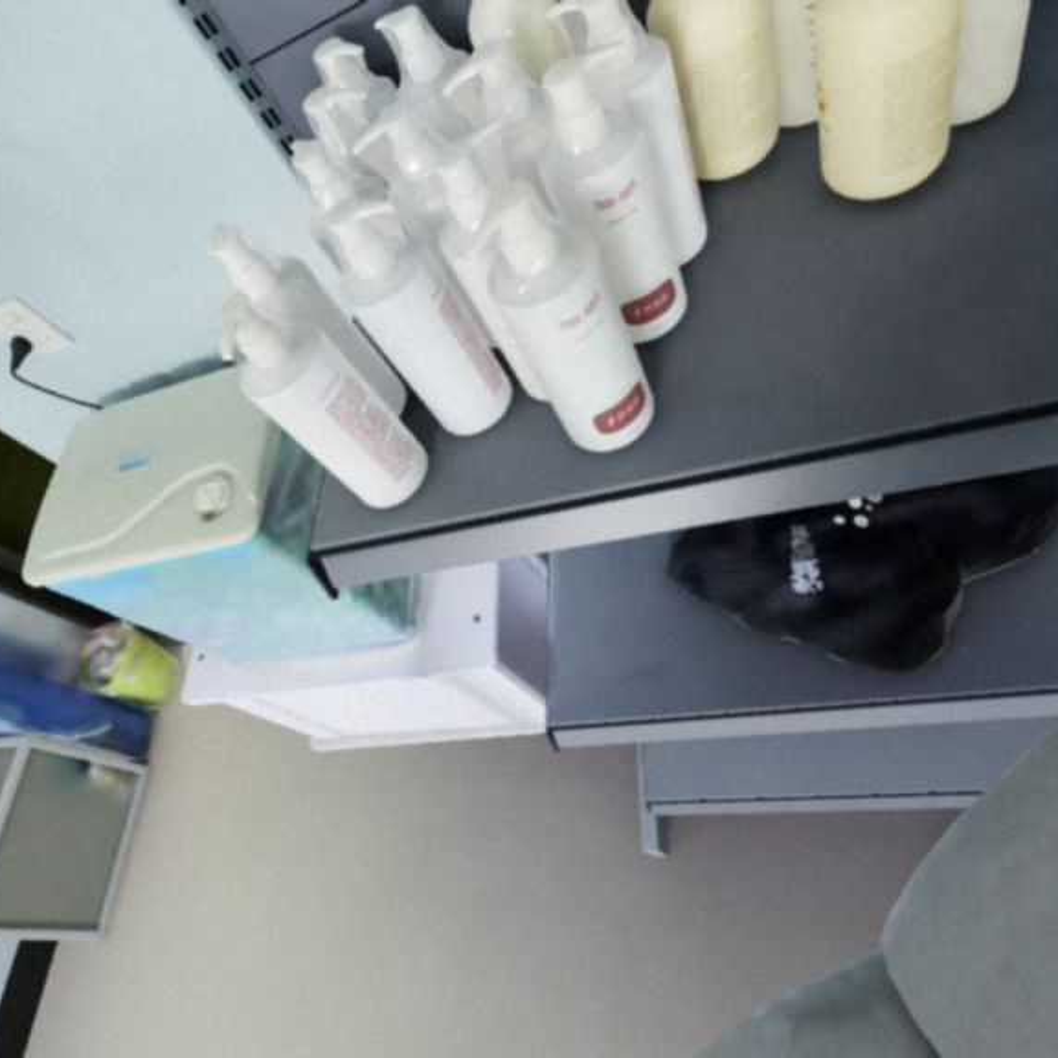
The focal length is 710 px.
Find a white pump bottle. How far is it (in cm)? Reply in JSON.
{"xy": [292, 393], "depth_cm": 41.0}
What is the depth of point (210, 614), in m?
1.002
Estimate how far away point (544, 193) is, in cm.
45.0
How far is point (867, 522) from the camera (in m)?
0.732
